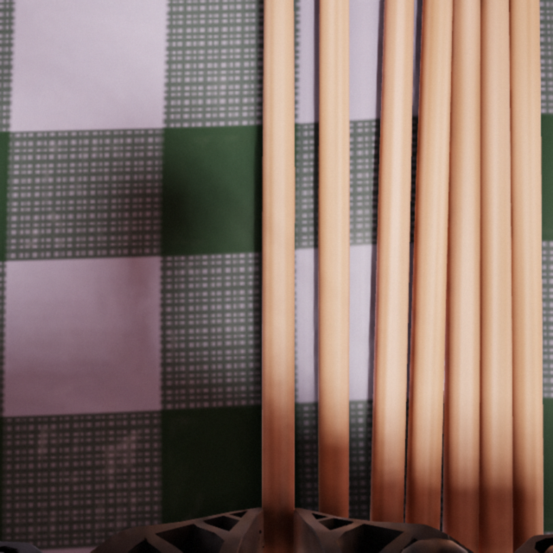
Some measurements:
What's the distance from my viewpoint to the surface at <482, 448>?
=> approximately 11.1 cm
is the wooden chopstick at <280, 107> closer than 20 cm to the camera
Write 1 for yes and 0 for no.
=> 1
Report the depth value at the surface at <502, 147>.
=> approximately 11.3 cm
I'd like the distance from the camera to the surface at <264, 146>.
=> approximately 11.0 cm
